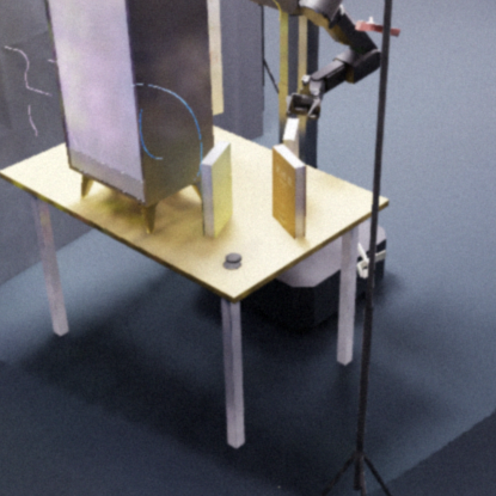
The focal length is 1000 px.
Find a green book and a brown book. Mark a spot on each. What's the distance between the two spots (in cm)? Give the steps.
Green book: at (216, 158), depth ≈ 322.2 cm
Brown book: at (291, 181), depth ≈ 323.1 cm
Difference in the image plane ≈ 25.0 cm
Depth difference = 323.1 - 322.2 = 0.9 cm
Distance = √(difference in the image plane² + depth difference²) = √(25.0² + 0.9²) = 25.0 cm
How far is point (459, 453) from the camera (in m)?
3.603
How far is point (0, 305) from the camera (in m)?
4.277
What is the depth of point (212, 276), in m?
3.158
